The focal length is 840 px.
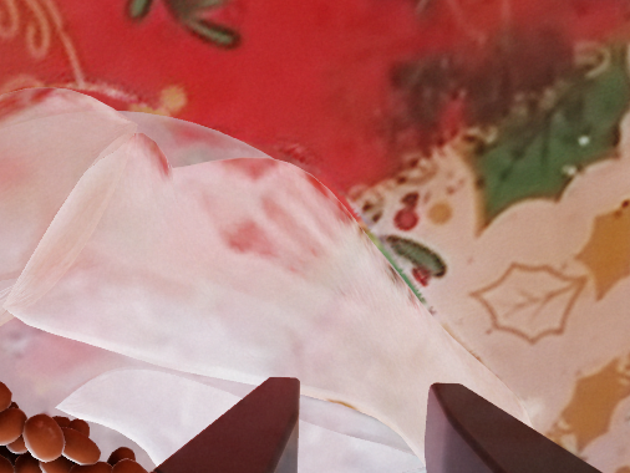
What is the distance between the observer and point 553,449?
85 millimetres

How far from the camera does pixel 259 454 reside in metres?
0.081

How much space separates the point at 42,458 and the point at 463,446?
10.6 cm

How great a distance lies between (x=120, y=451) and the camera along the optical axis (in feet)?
0.573

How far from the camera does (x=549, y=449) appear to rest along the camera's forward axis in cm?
8.5

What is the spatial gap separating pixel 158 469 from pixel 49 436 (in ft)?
0.321

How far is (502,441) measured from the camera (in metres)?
0.087

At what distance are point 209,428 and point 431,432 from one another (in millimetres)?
32

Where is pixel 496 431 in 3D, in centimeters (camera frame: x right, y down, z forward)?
(1.9, 2.1, 9.0)

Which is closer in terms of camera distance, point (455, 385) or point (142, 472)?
point (455, 385)

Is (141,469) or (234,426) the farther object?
(141,469)

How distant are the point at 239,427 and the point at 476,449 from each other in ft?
0.079

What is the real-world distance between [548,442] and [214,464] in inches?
1.36

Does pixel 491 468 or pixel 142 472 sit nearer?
pixel 491 468

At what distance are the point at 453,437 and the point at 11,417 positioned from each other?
0.344 ft

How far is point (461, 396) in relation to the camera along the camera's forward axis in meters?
0.102

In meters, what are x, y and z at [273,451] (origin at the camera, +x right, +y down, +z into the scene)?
(-0.004, 0.021, 0.082)

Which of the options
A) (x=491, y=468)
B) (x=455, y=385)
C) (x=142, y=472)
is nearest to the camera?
(x=491, y=468)

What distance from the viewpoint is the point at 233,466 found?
7.8 centimetres

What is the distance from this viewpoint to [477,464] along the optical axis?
3.34 inches

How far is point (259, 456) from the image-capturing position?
0.080 metres

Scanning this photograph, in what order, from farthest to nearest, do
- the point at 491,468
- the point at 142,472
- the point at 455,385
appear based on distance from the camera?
the point at 142,472 → the point at 455,385 → the point at 491,468

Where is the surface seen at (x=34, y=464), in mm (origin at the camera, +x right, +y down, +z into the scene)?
(-57, 47, 171)
